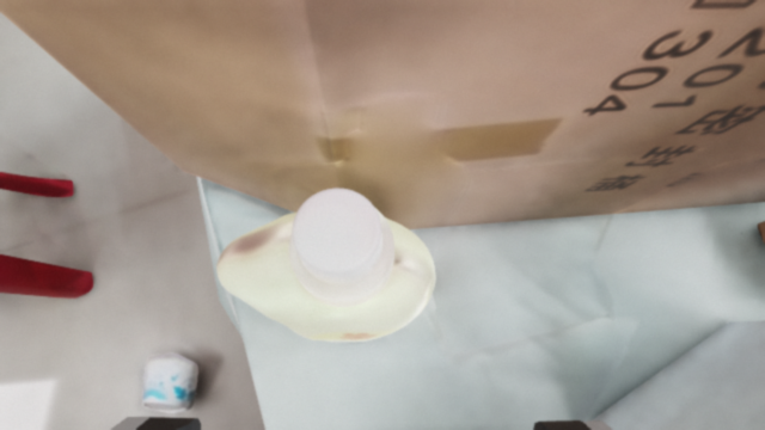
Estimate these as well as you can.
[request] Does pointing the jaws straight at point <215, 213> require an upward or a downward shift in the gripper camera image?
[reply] up
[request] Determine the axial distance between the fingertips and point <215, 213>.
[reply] 37.2 cm
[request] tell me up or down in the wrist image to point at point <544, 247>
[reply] up
